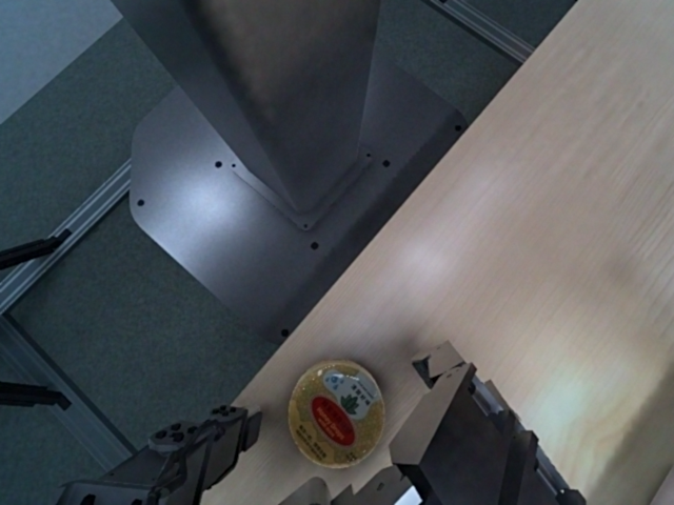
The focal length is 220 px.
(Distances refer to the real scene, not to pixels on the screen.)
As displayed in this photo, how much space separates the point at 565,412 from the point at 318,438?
20.0cm

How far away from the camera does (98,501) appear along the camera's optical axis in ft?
0.238

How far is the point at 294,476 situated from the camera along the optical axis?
173 mm

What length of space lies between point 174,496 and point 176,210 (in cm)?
38.4

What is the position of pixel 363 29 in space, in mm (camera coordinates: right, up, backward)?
(20, 164, -162)

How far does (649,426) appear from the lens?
0.178 m

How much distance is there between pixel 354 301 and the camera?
0.625 ft

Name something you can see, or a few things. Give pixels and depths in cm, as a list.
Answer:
- round gold candy tin (348,422): 15.9 cm

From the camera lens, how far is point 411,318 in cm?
18.9

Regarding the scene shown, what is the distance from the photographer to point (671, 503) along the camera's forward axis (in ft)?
0.526

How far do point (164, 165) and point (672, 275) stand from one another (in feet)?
2.105

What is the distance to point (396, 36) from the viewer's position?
2.889ft

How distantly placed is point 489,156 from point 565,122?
0.084m

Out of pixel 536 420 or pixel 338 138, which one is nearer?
pixel 536 420

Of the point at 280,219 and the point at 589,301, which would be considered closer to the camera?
the point at 589,301

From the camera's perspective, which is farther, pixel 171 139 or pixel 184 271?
pixel 184 271

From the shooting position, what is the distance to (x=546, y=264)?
19.4 centimetres

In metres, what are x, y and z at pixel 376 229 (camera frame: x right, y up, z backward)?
(0.065, 0.037, -0.363)
